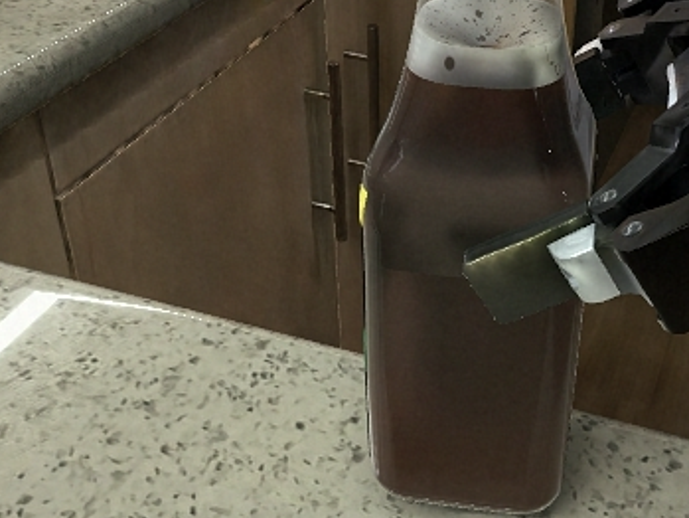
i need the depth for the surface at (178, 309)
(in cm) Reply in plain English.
Its depth is about 45 centimeters.

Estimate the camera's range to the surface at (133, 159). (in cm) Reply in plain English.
81 centimeters.

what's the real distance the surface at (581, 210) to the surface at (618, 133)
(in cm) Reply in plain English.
approx 198 centimeters

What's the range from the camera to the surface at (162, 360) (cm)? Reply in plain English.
I'd estimate 42 centimeters.

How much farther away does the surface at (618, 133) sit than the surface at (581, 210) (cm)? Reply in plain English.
The surface at (618, 133) sits 190 centimeters further back.

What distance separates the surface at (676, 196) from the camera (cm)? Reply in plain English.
It's roughly 26 centimeters from the lens.

